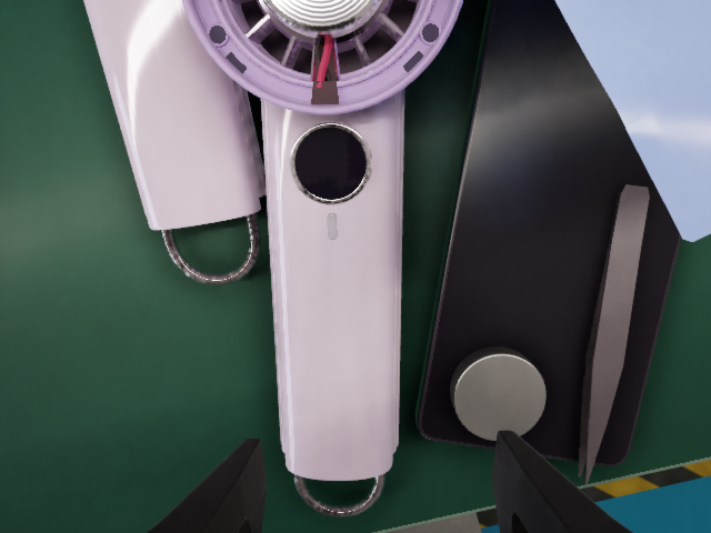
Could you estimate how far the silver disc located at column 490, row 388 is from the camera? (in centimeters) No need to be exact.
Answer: around 17cm
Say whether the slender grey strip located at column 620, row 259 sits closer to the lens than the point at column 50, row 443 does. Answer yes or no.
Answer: yes
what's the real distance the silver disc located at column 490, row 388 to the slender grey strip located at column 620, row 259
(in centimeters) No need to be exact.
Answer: around 6cm
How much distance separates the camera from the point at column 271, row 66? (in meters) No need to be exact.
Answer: around 0.12m
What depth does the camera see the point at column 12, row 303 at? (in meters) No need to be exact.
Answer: around 0.19m
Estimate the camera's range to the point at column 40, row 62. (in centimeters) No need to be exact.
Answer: around 18cm
